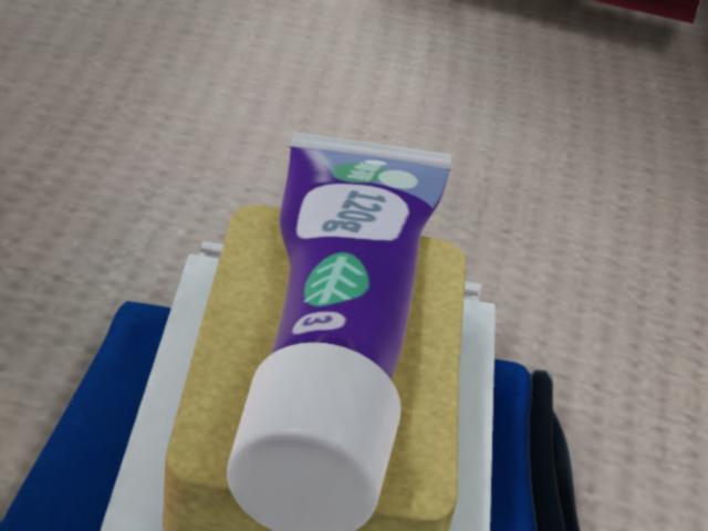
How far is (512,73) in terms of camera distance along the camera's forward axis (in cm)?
59.8

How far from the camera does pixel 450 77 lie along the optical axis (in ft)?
1.929

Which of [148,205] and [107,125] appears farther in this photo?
[107,125]

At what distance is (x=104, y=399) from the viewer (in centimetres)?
38.3

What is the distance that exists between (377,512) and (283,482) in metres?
0.028

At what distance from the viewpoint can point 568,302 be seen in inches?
18.80

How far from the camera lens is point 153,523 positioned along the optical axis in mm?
313

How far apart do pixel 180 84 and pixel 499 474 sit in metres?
0.253

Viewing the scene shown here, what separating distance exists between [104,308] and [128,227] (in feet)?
0.148

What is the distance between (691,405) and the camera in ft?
1.457

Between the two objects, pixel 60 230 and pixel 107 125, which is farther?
pixel 107 125

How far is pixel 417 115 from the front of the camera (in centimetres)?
56.0

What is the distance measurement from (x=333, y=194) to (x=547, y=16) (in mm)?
318

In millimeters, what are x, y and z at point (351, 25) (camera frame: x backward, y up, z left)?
(-612, 115, 1)

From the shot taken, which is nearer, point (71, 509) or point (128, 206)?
point (71, 509)

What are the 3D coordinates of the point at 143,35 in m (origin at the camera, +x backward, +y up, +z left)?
(-0.580, 0.104, 0.096)

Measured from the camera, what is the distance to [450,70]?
1.946 ft
